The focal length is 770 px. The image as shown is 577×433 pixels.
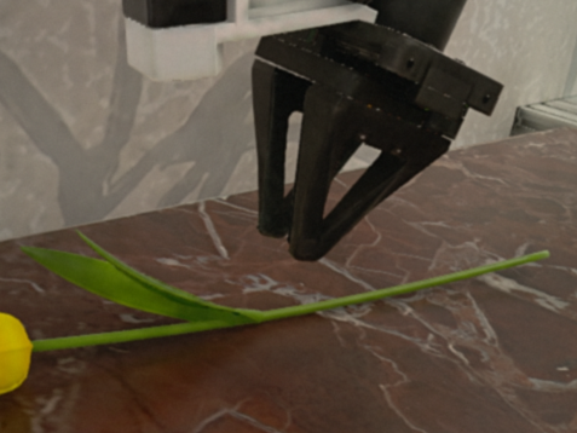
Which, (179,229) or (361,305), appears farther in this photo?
(179,229)

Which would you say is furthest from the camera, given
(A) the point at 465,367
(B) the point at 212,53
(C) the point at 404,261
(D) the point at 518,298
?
(C) the point at 404,261

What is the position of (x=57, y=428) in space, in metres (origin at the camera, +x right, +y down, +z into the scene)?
(-0.086, 0.079, 0.284)

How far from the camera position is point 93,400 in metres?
0.302

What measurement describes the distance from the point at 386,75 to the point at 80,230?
0.207 metres

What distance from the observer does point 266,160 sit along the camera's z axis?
341mm

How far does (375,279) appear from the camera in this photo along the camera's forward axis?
42.7cm

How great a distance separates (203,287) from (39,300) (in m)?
0.082

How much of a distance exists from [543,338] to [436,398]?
0.088 metres

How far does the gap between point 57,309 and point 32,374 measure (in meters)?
0.054

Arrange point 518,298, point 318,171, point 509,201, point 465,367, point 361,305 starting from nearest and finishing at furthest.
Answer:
point 318,171
point 465,367
point 361,305
point 518,298
point 509,201

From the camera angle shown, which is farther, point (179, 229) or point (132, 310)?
point (179, 229)

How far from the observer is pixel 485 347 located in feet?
1.225

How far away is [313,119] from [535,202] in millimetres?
317

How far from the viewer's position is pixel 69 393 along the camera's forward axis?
0.304 meters

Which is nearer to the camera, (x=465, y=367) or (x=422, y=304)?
(x=465, y=367)

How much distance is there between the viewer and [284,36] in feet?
1.071

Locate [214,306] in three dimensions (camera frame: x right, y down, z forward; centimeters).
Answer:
(-3.3, 4.0, 34.3)

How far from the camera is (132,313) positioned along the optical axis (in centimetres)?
36.6

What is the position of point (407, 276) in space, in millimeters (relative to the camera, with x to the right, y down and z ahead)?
(67, 34, 436)

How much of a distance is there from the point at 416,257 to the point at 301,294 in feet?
0.303

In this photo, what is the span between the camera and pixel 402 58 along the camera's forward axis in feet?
0.914

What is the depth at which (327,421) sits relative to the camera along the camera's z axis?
1.008ft
